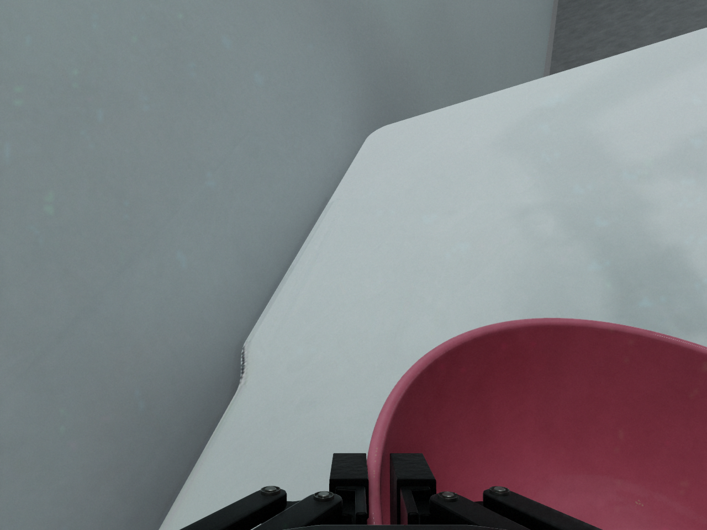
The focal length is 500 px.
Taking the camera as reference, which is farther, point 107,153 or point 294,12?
point 294,12

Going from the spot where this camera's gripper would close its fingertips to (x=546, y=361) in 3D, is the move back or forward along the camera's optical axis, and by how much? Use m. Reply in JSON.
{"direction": "forward", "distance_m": 0.050}

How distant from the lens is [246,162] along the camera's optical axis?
492 mm

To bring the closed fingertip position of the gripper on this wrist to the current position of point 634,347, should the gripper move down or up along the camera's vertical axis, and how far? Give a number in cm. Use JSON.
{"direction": "up", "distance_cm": 2.7}

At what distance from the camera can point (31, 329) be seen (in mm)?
306

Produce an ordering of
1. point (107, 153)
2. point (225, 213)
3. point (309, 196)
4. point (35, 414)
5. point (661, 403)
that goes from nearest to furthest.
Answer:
point (661, 403) → point (35, 414) → point (107, 153) → point (225, 213) → point (309, 196)

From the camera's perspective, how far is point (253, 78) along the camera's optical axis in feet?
1.694

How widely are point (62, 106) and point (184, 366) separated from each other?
0.208 m

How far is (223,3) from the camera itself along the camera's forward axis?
0.492 meters

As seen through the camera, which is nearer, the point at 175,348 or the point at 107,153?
the point at 107,153

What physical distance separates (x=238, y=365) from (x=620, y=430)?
33.8cm

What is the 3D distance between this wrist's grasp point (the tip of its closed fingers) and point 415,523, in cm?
3.7

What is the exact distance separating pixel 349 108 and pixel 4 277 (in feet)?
1.603

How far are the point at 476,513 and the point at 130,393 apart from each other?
330 mm

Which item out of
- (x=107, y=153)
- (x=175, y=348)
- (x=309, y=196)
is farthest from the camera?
(x=309, y=196)

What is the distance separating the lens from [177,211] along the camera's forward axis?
0.412 m

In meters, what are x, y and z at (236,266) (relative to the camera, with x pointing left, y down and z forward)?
(0.108, 0.002, 0.462)

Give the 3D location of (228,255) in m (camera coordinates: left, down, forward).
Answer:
(0.113, -0.009, 0.456)

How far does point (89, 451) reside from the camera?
12.88 inches

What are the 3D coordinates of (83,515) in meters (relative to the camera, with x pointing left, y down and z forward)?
(0.172, 0.159, 0.319)

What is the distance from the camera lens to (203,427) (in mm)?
407

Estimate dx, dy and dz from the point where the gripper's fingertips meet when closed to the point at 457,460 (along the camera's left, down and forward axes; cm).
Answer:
(-2.9, 1.1, 4.4)

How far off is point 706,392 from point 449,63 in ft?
3.444

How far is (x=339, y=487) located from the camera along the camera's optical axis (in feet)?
0.327

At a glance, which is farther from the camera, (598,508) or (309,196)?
(309,196)

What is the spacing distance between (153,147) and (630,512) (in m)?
0.386

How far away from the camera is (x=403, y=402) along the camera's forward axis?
0.438 feet
